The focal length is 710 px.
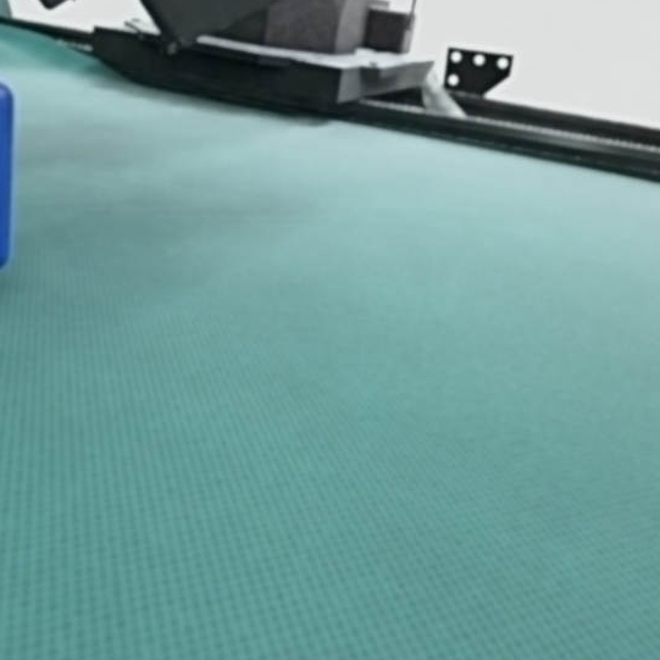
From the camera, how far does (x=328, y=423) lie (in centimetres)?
13.3

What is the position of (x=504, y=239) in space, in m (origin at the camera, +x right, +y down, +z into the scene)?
(0.063, -0.034, 0.264)

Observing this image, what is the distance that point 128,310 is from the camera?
0.16 m

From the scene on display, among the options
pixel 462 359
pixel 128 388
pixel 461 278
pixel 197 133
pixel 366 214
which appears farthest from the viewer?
pixel 197 133

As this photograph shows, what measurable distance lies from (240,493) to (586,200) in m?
0.29

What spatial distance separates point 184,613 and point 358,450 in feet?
0.15

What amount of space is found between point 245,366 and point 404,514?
4.7cm

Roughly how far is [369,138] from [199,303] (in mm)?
281

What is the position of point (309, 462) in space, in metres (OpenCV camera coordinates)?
(-0.004, 0.021, 0.122)

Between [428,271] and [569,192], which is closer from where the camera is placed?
[428,271]

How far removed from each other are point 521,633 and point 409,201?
216mm

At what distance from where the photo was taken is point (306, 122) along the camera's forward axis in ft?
1.46

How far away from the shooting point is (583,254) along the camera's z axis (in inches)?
10.34

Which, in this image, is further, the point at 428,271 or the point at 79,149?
the point at 79,149

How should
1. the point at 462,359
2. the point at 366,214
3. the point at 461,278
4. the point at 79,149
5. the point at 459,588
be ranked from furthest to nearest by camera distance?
the point at 79,149, the point at 366,214, the point at 461,278, the point at 462,359, the point at 459,588

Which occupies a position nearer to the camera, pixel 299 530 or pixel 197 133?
pixel 299 530

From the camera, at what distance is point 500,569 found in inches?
4.27

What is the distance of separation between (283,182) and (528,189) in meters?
0.13

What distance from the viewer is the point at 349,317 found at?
17.8cm

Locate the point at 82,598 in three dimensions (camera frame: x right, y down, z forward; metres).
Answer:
(-0.030, 0.032, 0.089)

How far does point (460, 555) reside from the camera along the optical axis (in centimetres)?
10.9

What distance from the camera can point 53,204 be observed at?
21.9cm

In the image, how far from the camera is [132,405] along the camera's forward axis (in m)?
0.13
